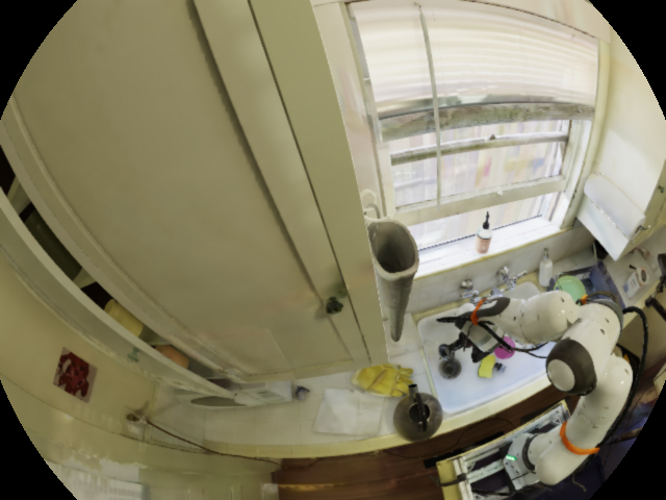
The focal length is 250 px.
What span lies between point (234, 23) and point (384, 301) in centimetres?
49.2

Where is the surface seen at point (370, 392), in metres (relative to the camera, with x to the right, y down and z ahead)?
(0.149, 0.557, 0.848)

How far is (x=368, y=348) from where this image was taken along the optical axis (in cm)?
53.9

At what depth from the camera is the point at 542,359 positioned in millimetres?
837

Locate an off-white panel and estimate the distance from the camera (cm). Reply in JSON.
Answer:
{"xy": [80, 318], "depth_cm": 35.7}

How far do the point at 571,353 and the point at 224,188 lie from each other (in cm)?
54.8

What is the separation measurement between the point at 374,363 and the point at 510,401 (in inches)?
25.69

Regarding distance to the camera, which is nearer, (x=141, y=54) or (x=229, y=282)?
(x=141, y=54)

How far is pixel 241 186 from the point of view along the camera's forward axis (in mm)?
247

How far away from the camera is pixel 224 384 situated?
0.738 metres

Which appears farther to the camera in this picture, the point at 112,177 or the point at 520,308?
the point at 520,308

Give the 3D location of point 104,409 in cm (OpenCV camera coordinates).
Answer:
(-75.3, 52.7, 43.1)

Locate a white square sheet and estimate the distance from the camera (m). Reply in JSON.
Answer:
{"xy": [344, 407], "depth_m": 0.853}

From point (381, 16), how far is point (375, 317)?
0.607 m

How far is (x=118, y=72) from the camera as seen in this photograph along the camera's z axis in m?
0.129

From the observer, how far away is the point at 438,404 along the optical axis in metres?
0.683

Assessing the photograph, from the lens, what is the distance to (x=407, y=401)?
2.349 ft

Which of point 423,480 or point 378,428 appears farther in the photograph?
point 423,480

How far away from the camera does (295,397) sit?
0.929 metres

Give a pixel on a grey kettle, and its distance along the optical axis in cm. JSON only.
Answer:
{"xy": [414, 416], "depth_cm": 75.5}
